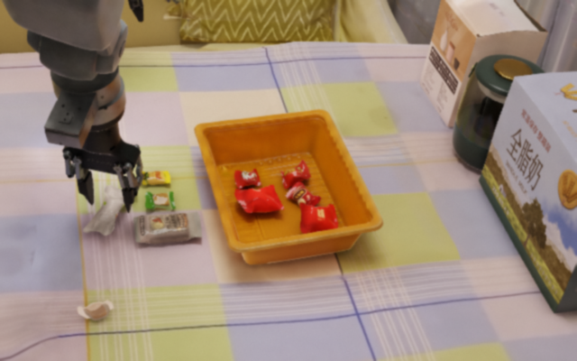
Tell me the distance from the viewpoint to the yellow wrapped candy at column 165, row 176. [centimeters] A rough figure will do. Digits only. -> 122
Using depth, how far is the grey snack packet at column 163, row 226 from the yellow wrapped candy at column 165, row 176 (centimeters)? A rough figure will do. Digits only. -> 12
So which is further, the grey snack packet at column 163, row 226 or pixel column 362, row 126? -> pixel column 362, row 126
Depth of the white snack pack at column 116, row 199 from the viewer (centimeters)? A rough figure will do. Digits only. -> 116
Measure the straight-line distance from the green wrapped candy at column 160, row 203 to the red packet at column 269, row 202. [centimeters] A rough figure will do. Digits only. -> 15
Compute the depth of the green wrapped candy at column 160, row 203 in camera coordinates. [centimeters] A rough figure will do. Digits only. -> 117
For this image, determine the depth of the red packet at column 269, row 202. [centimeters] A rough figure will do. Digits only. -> 117
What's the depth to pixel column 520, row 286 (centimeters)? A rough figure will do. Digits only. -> 113
